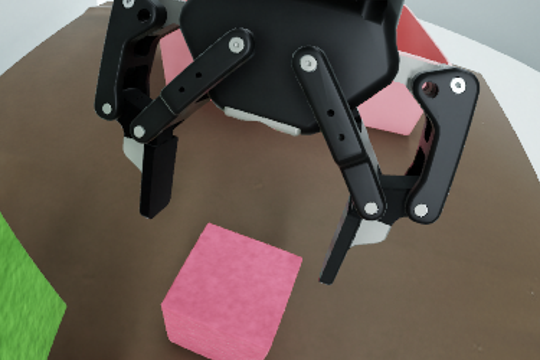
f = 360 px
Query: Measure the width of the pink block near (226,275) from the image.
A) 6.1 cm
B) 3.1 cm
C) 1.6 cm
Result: A
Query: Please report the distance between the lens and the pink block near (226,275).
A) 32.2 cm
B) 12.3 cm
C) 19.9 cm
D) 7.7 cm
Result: C
